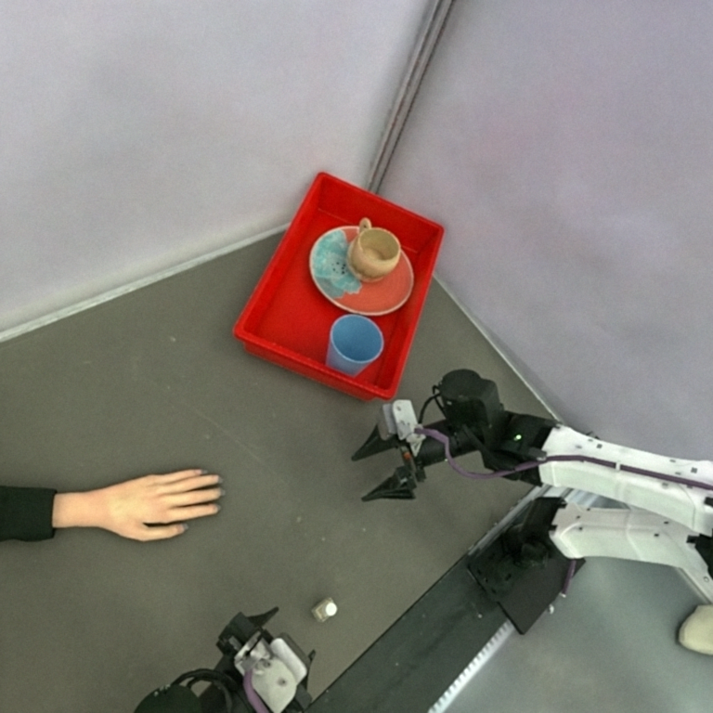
### Camera-to-pixel column 123, row 636 range?
650 mm

### Which would the camera see as farther away: pixel column 527, row 294 or pixel column 77, row 592?
Pixel column 527, row 294

### How far away from the viewer does the blue cup at column 353, row 347 sit?
886 mm

### Distance, pixel column 348, row 539 to the blue cup at column 353, row 347?
327 mm

### Which is nearest the camera out of pixel column 209, row 281 and pixel column 35, row 255?
Pixel column 35, row 255

### What's the spatial distance between pixel column 209, row 281 and pixel column 35, row 255?
281 mm

### For my depth test, please say which of pixel column 348, row 539 and pixel column 124, row 115 is the farther object.
Pixel column 348, row 539

### How far apart, point to point, are pixel column 77, row 592 and pixel column 124, row 115?
647 mm

